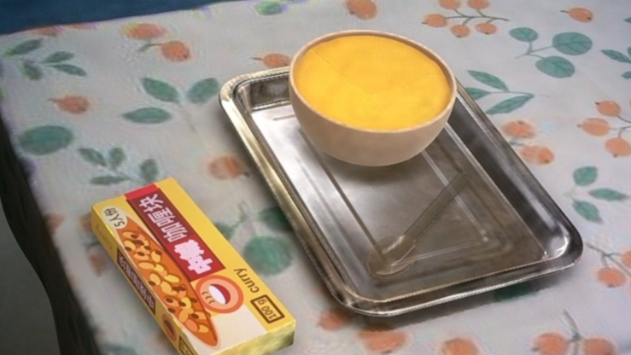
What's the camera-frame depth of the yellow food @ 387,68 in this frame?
roughly 99.1 centimeters
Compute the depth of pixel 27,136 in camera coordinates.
roughly 97.1 centimeters
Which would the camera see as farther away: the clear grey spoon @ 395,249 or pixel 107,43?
pixel 107,43
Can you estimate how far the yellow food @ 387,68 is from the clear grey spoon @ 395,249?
roughly 14.6 centimeters
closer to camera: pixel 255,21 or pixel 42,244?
pixel 42,244
